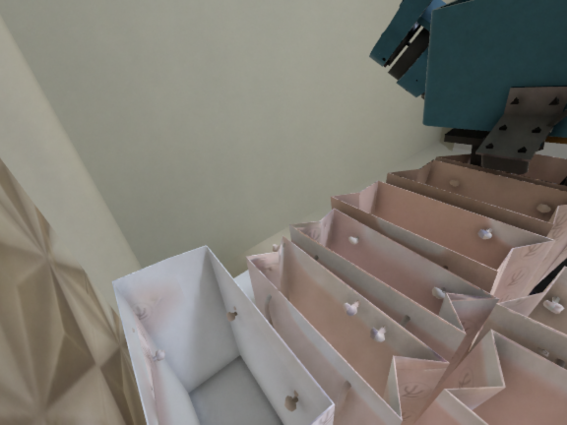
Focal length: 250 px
1. The spot at pixel (471,111) or the spot at pixel (445,181): which one is nearer the camera?
the spot at pixel (471,111)
2. how far is it the spot at pixel (445,181) to the spot at pixel (502,126)
6.6 centimetres
3. the spot at pixel (502,126) vs the spot at pixel (361,333), which is further away
the spot at pixel (502,126)
4. What's the distance to the spot at pixel (277,100) from the camera position?
121.6 centimetres
5. What is the distance between the camera and the spot at pixel (396,86)?
179.3 centimetres
6. What distance is the spot at pixel (443,8) from the camera at?
18.5 centimetres
7. What's the 3D distance the spot at pixel (443,8) to the spot at pixel (361,333)?
21.9 centimetres
